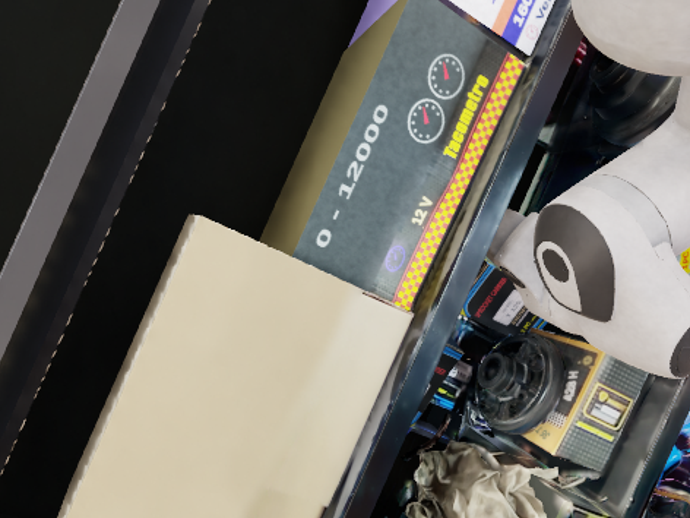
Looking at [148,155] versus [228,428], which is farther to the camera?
[148,155]

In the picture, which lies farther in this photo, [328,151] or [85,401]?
[85,401]

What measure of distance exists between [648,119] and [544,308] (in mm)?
279

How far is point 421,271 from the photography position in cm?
50.6

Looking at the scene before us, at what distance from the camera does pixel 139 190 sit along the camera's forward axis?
78.1cm

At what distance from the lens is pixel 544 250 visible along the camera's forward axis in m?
0.466

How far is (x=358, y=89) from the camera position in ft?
1.625

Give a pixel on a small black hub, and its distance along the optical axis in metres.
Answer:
(505, 385), 0.626 metres

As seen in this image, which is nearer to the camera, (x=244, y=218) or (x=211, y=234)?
(x=211, y=234)

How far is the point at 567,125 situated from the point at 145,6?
0.671 m

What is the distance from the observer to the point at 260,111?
2.748 ft

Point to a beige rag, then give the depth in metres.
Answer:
(455, 474), 0.669 metres

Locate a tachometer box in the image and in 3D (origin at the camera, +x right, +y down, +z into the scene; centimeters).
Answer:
(410, 75), at (5.6, -16.2, 48.0)

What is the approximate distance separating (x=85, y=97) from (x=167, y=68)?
400 millimetres

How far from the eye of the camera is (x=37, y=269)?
36.6cm

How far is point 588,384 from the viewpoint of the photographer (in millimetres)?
594

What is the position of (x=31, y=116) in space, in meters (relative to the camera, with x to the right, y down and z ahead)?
(-0.448, -0.204, 0.727)

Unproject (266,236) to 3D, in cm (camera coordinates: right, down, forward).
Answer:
(-9.2, -2.6, 60.9)

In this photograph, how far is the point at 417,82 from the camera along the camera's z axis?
48.3 centimetres

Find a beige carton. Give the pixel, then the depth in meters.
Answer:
[247,410], 0.454 meters

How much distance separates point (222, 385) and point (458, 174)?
0.290m
